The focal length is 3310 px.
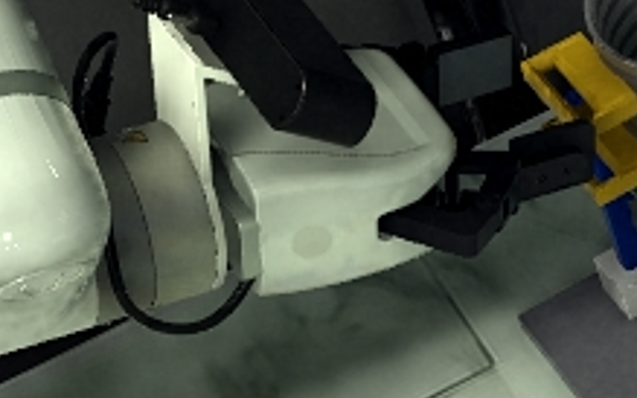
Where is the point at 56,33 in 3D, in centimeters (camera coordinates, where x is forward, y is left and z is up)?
(185.2, 14.6, 9.3)

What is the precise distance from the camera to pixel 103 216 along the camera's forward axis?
1.317 metres

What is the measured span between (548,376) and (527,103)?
32.1cm

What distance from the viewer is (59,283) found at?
52.60 inches

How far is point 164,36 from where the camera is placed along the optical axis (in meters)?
1.395

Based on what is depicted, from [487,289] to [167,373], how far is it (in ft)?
0.582

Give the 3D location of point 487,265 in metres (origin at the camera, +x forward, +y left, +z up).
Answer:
(1.759, -0.090, -0.036)

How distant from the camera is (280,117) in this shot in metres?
1.330

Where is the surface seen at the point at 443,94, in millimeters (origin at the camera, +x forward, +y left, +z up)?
(1513, -57, 48)

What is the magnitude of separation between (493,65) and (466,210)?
119mm

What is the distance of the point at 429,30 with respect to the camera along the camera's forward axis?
6.419ft

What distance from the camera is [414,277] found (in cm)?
176.9

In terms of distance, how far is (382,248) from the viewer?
1426 millimetres

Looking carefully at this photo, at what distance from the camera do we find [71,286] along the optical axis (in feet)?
4.418

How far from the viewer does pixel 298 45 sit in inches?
53.00
